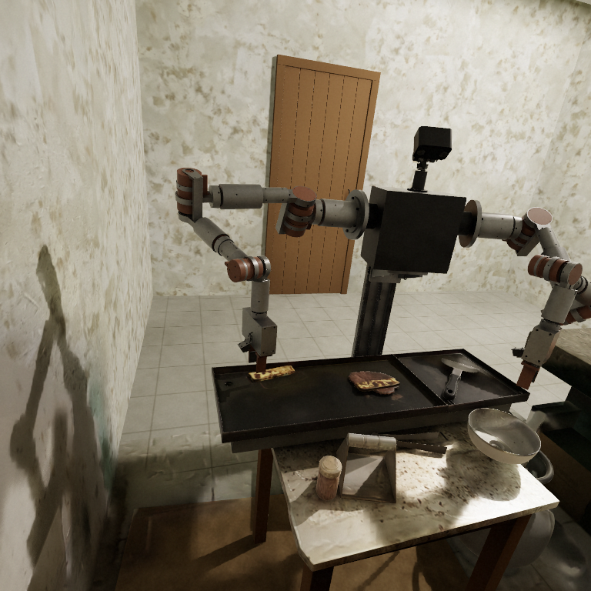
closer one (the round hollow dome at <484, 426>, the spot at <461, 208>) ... round hollow dome at <484, 426>
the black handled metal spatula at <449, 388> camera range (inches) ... 39.6
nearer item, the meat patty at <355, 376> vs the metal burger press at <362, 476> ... metal burger press
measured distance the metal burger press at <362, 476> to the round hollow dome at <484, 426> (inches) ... 15.6
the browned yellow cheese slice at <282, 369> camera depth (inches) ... 42.0
